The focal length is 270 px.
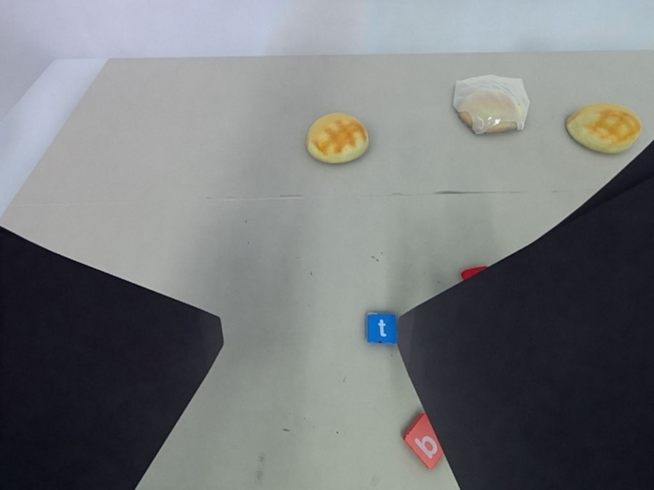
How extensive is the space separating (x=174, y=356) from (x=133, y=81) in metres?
0.689

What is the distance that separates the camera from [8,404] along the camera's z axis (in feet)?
0.110

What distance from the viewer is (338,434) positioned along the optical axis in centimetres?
25.8

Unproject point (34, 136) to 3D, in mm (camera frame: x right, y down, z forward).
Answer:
(-510, -190, 465)

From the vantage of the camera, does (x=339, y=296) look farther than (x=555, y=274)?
Yes

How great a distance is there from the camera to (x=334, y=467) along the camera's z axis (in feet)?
0.807

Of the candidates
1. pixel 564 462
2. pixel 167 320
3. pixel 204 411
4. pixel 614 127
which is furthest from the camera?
pixel 614 127

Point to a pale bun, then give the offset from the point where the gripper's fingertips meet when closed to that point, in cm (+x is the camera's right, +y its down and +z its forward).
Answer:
[479,111], offset (25.9, -25.2, 34.6)

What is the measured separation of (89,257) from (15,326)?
0.418m

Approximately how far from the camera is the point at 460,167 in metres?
0.421

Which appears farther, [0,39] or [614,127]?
[0,39]

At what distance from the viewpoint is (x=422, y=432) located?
0.821ft

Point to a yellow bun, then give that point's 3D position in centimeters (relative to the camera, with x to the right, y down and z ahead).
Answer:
[592,131], at (42.1, -18.0, 42.4)

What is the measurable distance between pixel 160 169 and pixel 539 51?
2.623ft

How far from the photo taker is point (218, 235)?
365mm

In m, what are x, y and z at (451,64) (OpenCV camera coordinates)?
(0.260, -0.379, 0.558)

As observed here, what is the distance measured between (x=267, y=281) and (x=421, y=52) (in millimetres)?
610

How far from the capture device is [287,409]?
10.55 inches

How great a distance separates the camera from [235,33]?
21.92 inches
